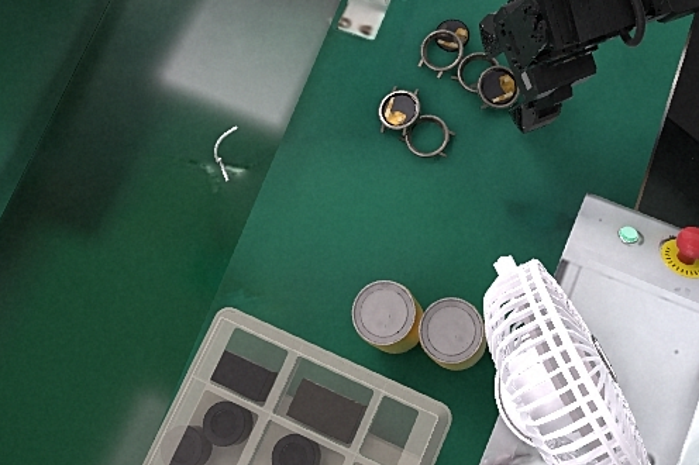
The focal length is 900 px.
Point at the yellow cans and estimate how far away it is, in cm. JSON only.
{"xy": [391, 319], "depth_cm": 76.8}
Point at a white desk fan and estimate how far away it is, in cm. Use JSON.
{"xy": [561, 368], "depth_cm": 50.0}
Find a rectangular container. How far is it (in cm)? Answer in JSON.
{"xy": [250, 398], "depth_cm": 77.7}
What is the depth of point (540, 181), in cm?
88.6
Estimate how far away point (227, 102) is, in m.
0.941
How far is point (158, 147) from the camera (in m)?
0.932
